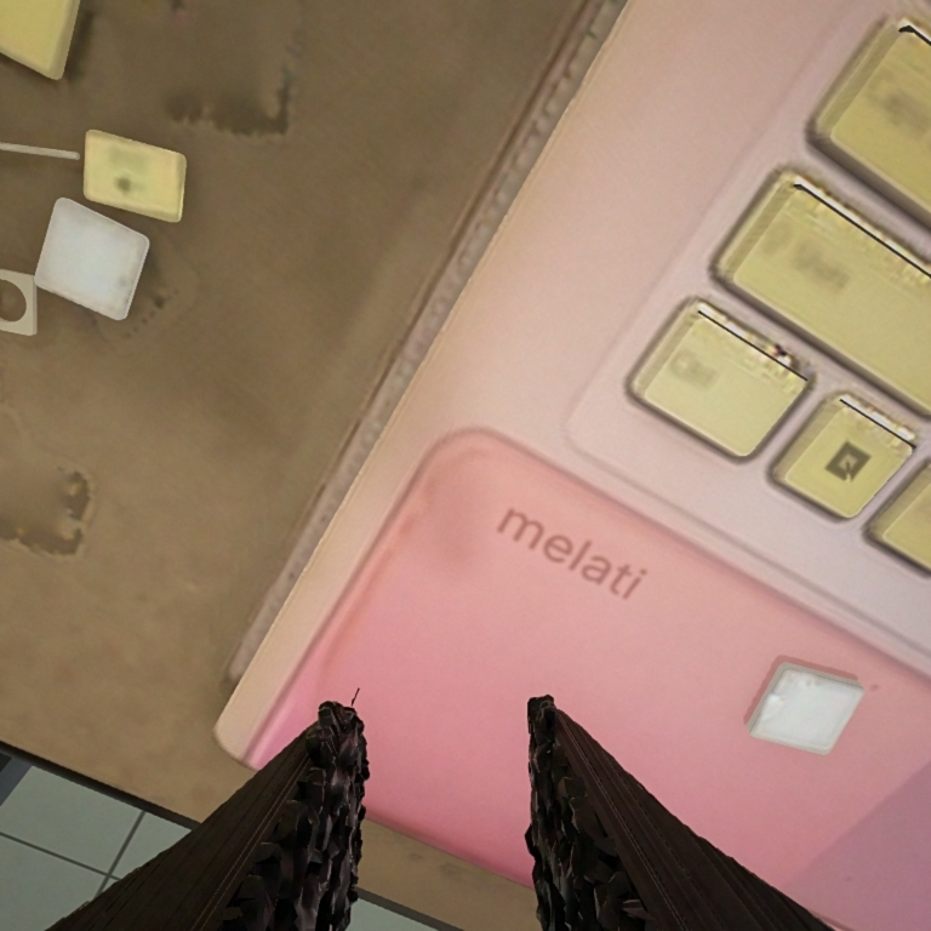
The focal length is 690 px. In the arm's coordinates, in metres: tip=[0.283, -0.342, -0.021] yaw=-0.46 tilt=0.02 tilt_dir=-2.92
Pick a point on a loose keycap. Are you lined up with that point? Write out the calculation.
Loose keycap: pixel (81, 251)
Spot straight below the gripper: (448, 635)
Error right in the picture ~ -0.057 m
Error up in the picture ~ 0.062 m
Picture right, in the arm's axes = (cos(yaw), sin(yaw)) = (cos(-0.46), sin(-0.46)) = (0.896, -0.444)
Picture up, in the arm's axes = (-sin(yaw), cos(yaw)) = (0.444, 0.896)
Move = error right * picture right + error up * picture up = -0.057 * (0.896, -0.444) + 0.062 * (0.444, 0.896) = (-0.024, 0.081) m
Target = tip + move = (0.283, -0.342) + (-0.024, 0.081) = (0.259, -0.261) m
Length of the move = sqrt((-0.024)**2 + 0.081**2) = 0.084 m
Lined up (within 0.02 m)? 0.084 >= 0.02, so no
